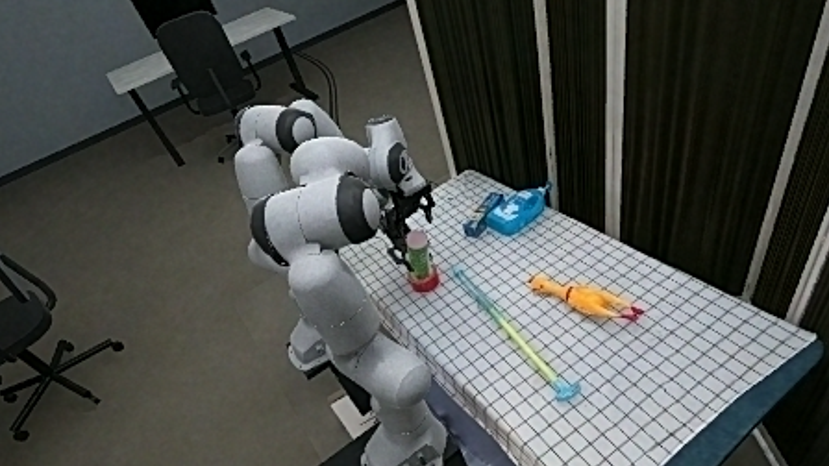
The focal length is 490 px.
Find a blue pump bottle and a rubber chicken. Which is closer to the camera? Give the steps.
Blue pump bottle: pixel (509, 224), depth ≈ 168.3 cm
Rubber chicken: pixel (585, 294), depth ≈ 137.7 cm
Comparison: 137.7 < 168.3
Closer to the camera: rubber chicken
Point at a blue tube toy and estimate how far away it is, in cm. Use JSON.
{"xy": [557, 383], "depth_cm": 124.9}
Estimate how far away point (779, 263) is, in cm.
153.1
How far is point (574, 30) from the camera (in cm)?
158.0
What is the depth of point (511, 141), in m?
2.203
